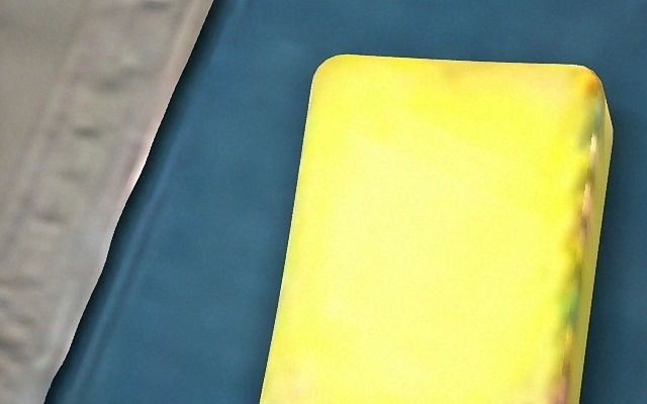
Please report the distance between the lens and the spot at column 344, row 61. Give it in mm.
565 millimeters
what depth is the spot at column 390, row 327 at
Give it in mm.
534 millimeters
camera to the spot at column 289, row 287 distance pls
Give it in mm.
543 millimeters
